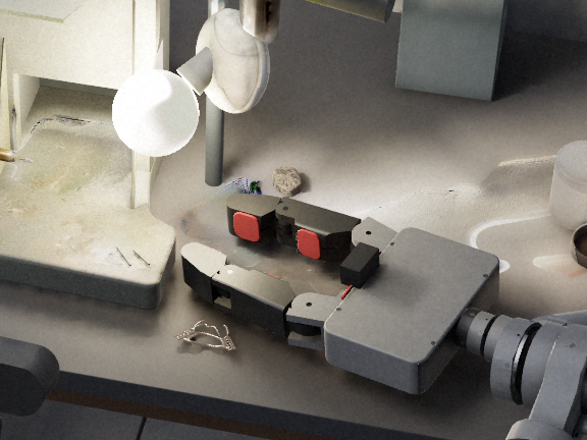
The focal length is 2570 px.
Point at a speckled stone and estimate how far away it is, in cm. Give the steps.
Pixel: (291, 184)
Edges: (272, 182), (301, 182)
Apparent span = 301 - 272 = 29 px
Physical span ≈ 3.2 cm
Depth = focal length × physical span / apparent span = 2570 × 3.2 / 29 = 283.6 cm
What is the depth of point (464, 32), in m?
2.802
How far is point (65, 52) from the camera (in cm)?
261.0
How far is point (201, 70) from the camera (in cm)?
256.6
